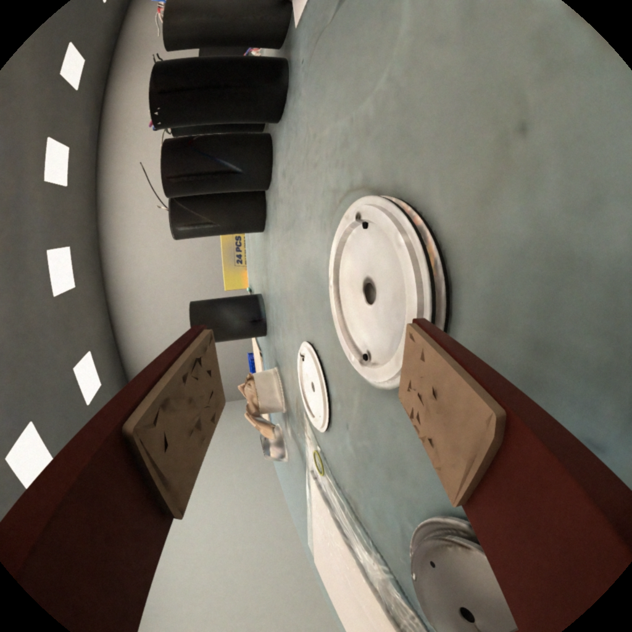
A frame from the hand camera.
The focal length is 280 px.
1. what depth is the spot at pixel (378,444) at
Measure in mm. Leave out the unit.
153
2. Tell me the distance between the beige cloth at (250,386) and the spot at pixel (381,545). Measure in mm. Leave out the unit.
341
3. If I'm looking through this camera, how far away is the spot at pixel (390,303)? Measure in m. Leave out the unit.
0.114
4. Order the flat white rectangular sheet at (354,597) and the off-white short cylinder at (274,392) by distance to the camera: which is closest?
flat white rectangular sheet
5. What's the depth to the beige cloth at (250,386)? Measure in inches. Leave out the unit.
17.7
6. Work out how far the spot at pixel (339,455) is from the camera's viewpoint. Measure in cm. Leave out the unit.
22.5
